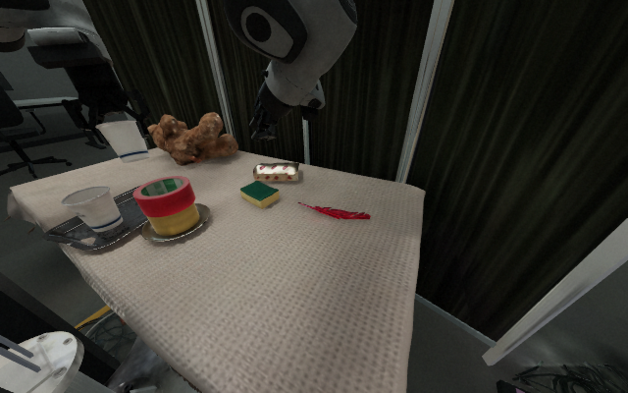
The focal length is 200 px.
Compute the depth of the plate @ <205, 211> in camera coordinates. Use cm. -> Approx. 50.1 cm
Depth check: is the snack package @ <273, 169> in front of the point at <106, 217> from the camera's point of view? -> Nope
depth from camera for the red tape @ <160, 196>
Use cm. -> Approx. 38.8 cm
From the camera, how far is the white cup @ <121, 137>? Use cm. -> Approx. 44.1 cm
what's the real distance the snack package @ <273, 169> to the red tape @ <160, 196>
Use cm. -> Approx. 31.0 cm
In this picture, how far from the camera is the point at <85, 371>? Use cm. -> Approx. 62.6 cm
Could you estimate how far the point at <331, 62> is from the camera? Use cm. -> Approx. 31.9 cm
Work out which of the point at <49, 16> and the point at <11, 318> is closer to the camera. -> The point at <49, 16>
